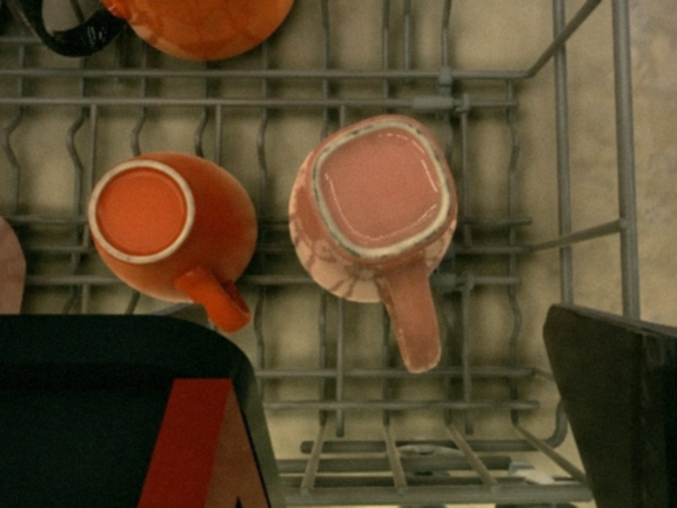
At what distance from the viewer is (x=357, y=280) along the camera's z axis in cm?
19.7

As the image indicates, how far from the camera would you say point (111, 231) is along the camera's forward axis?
8.46 inches

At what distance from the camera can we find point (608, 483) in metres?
0.113

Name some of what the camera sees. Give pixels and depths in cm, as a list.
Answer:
- small red orange cup (134,225): 21.5 cm
- grey dish rack (423,467): 20.9 cm
- salmon pink cup (387,246): 17.7 cm

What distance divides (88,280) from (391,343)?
0.143 metres

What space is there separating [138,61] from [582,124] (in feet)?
0.729

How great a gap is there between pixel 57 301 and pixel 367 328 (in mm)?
148

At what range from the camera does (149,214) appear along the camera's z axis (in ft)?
0.706

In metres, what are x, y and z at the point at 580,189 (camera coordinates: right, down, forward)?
(0.119, -0.032, 0.278)

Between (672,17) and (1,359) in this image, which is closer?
(1,359)

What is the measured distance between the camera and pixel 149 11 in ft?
0.776

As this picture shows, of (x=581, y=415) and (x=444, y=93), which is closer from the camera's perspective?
(x=581, y=415)

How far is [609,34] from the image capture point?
28.4 cm

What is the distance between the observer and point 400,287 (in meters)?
0.193

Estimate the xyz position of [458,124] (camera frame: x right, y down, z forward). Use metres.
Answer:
(0.060, -0.064, 0.283)

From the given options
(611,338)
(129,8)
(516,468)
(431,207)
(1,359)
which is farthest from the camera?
(129,8)

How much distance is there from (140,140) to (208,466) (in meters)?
0.285

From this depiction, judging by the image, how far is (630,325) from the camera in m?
0.107
